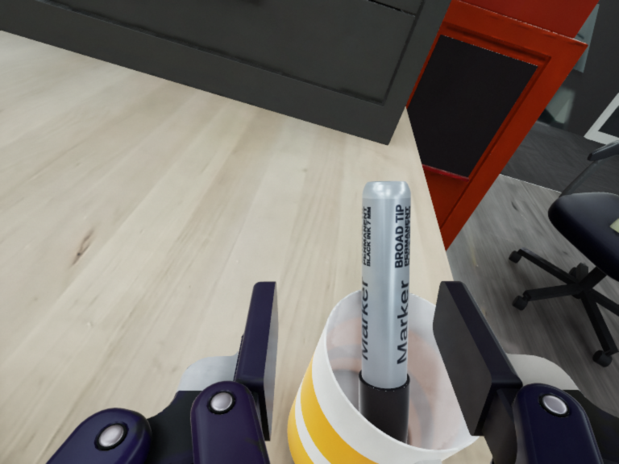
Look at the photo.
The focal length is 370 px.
the point at (x=463, y=396) observed depth = 9.4cm
less depth (the point at (x=249, y=347) vs the point at (x=29, y=323)) = The point at (x=249, y=347)
the point at (x=60, y=186) depth = 29.1cm
farther object (the point at (x=2, y=205) | the grey pen at pixel (x=382, y=280)) = The point at (x=2, y=205)
depth offset the point at (x=114, y=6) relative to the point at (x=39, y=155) = 13.8cm
point-to-point distance the point at (x=29, y=323)–the grey pen at pixel (x=382, y=280) = 19.6cm
